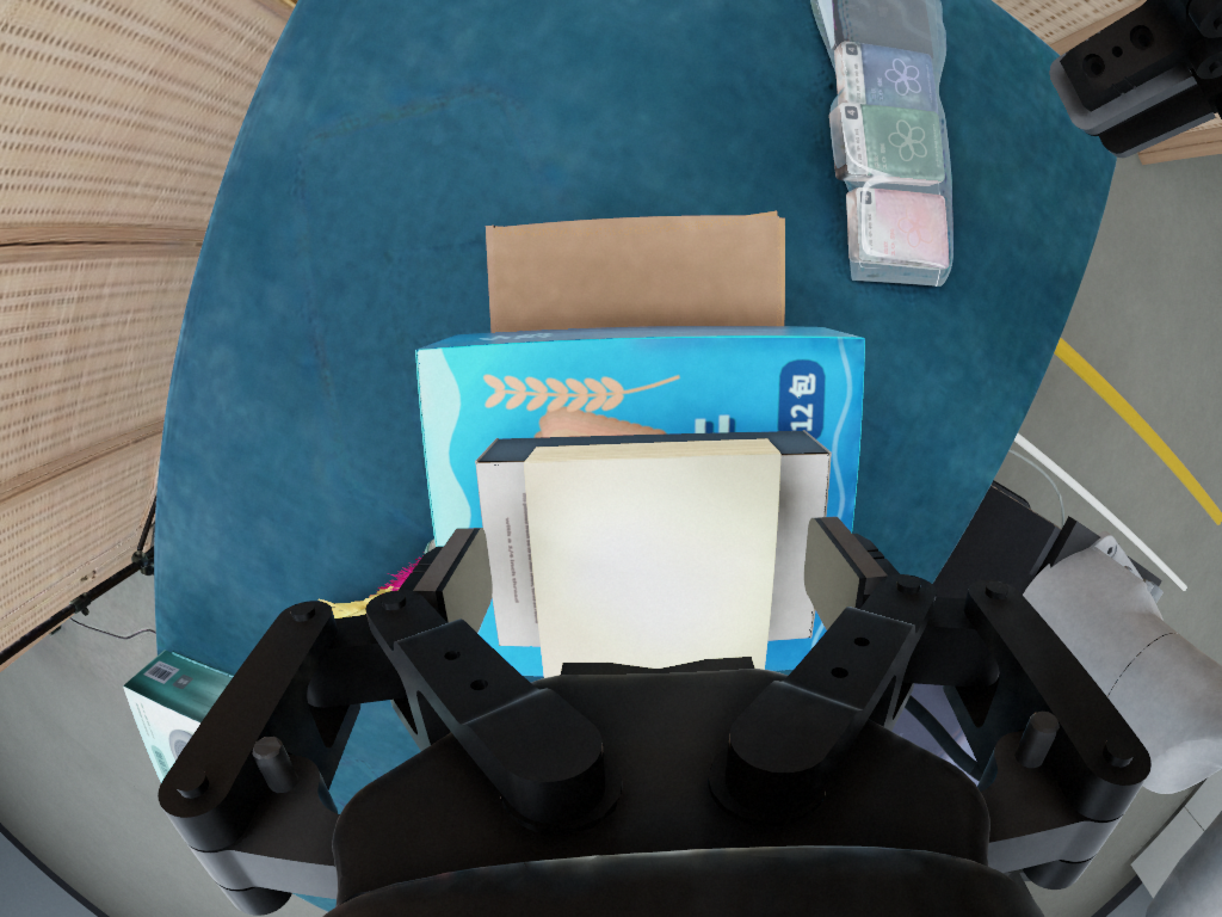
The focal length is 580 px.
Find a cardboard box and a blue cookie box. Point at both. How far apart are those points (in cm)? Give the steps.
Cardboard box: pixel (724, 256), depth ≈ 23.1 cm
Blue cookie box: pixel (562, 379), depth ≈ 19.6 cm
Difference in the image plane ≈ 8.7 cm
Depth difference = 23.1 - 19.6 = 3.5 cm
Straight-line distance = √(difference in the image plane² + depth difference²) = √(8.7² + 3.5²) = 9.4 cm
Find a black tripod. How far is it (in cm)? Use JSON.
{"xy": [142, 566], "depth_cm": 103.3}
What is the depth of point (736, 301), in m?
0.24
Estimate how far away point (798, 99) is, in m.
0.34
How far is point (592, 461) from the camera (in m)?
0.15
